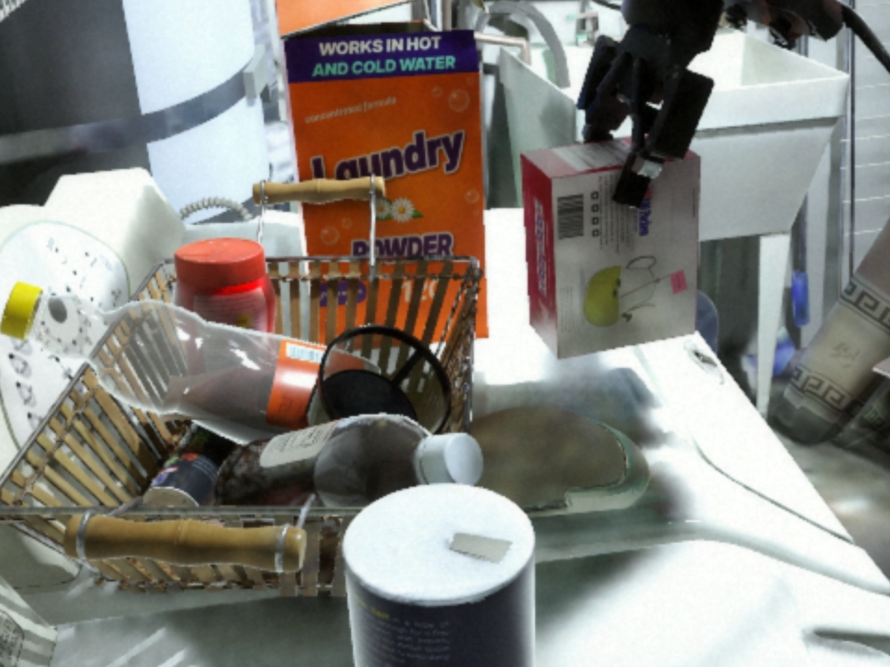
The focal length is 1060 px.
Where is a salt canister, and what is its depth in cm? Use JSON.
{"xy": [471, 627], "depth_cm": 44.0}
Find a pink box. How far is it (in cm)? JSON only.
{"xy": [591, 277], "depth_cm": 78.4}
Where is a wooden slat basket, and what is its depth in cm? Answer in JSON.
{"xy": [151, 565], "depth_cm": 60.3}
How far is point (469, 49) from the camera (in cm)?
84.5
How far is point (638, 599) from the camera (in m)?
0.636
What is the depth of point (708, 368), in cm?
102.4
